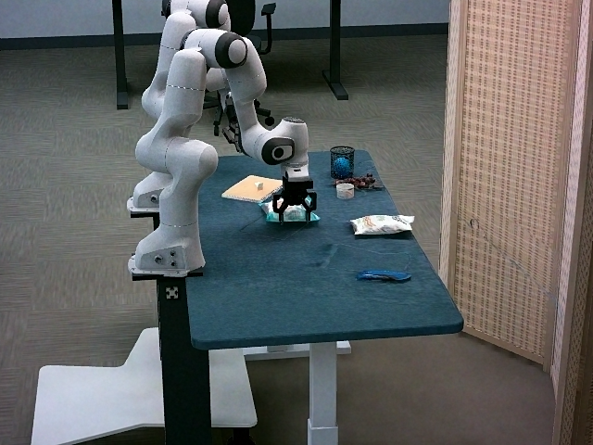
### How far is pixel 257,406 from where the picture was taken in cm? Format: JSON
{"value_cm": 438}

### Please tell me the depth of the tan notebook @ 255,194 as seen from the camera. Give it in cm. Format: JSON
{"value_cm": 420}

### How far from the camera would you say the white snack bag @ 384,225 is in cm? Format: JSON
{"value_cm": 386}

